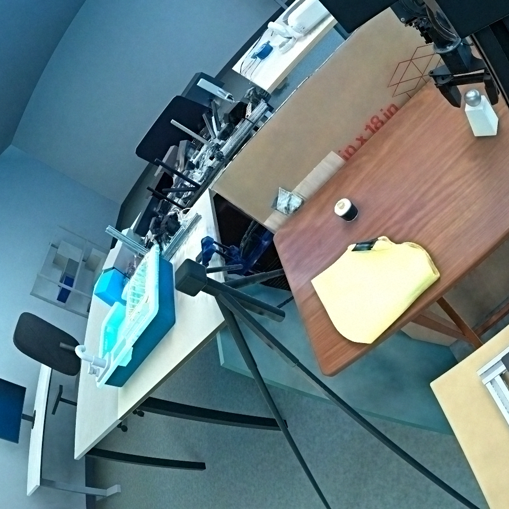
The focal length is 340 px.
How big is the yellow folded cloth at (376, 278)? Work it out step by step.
Physical span: about 16.6 cm
Endpoints: (331, 320), (416, 243)
Apparent span = sqrt((416 - 331)^2 + (320 - 243)^2) = 115 px
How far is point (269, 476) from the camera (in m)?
1.245
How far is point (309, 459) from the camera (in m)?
1.159
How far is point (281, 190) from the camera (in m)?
0.658
